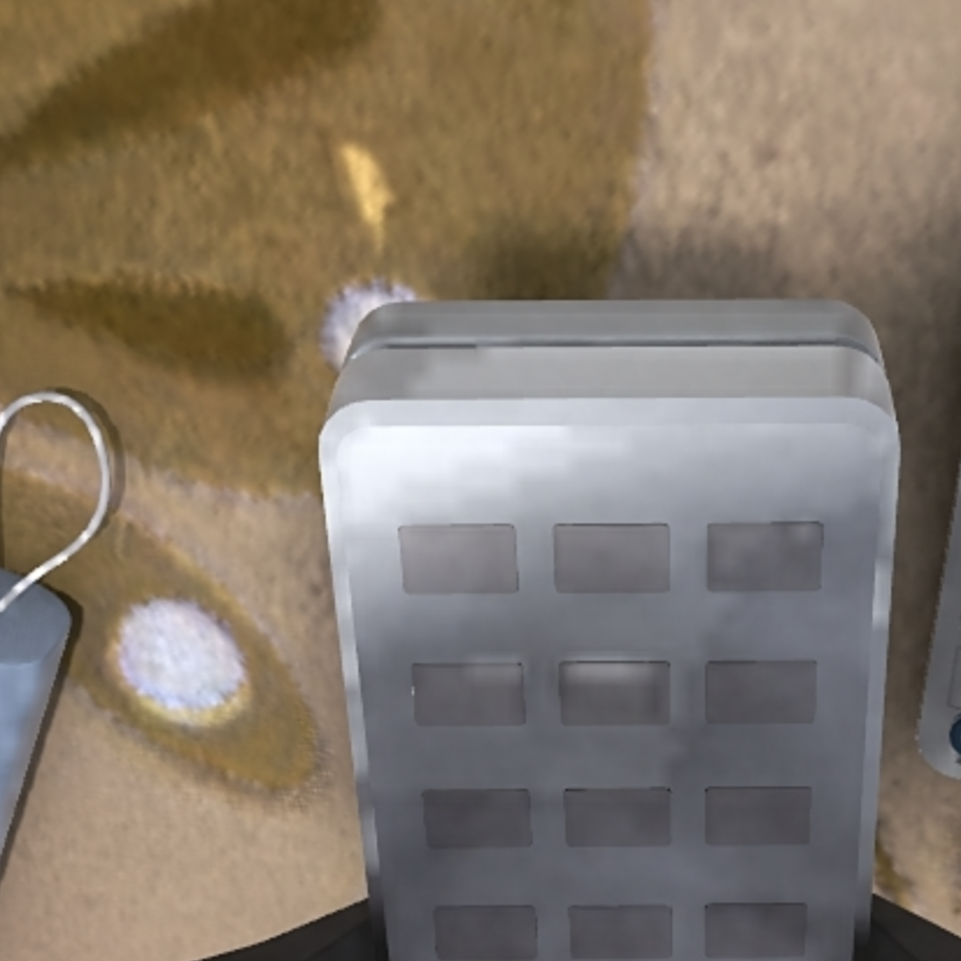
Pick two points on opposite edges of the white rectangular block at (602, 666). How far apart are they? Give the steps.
Physical size ≈ 4.8 cm
Endpoints: (342, 666), (885, 666)
Size in pixels = 885 - 342 = 543 px
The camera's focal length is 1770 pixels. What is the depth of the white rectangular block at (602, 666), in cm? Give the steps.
Distance = focal length × physical size / size in pixels = 1770 × 4.8 / 543 = 15.6 cm
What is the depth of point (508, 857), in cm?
16.6
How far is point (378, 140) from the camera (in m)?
0.29
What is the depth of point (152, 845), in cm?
37.9
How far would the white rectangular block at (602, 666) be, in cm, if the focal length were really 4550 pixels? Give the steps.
Distance = focal length × physical size / size in pixels = 4550 × 4.8 / 543 = 40.2 cm
